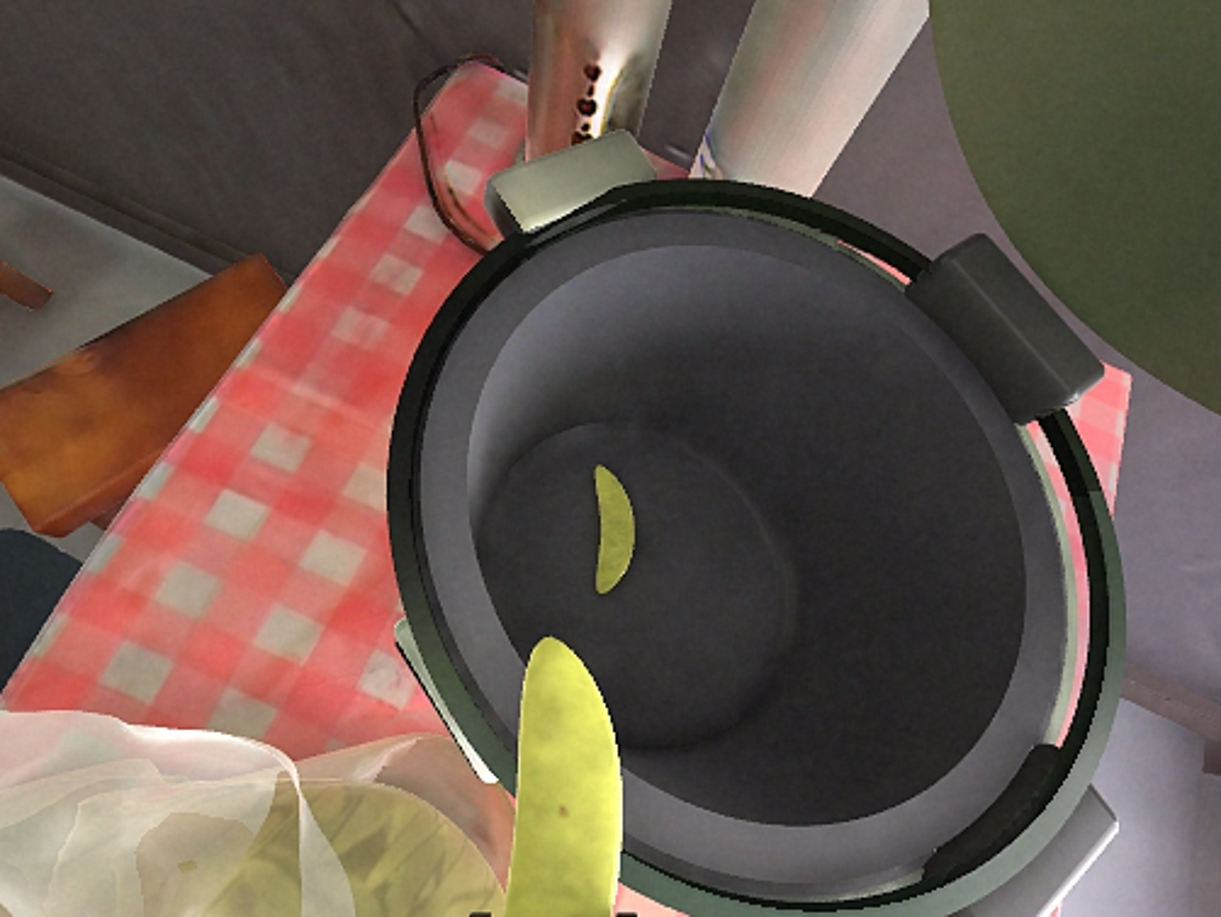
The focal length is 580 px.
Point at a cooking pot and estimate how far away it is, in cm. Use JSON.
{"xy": [854, 458], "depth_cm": 31.9}
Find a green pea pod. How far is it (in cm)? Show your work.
Pixel: (567, 864)
Edge pixels: (513, 847), (620, 856)
Size in the image = √((620 − 513)² + (856 − 847)²) = 107 px
Real size ≈ 2.4 cm
Depth = focal length × real size ÷ size in the image = 580 × 2.4 ÷ 107 = 13.0 cm
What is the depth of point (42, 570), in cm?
83.2
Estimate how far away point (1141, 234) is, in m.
0.191
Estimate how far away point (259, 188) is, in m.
0.935
